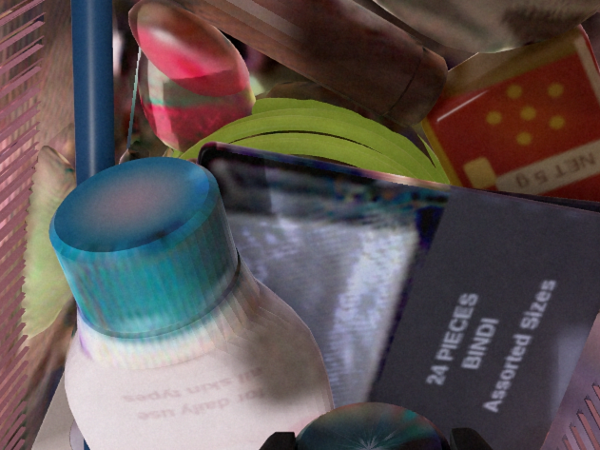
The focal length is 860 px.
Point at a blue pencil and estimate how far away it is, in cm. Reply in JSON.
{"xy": [94, 156], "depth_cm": 15.5}
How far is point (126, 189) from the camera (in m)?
0.13
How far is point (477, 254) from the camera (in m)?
0.16
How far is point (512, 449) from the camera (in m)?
0.18
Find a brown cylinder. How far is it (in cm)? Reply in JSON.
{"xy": [358, 45], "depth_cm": 15.7}
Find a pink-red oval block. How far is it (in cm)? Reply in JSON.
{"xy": [199, 69], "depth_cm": 16.5}
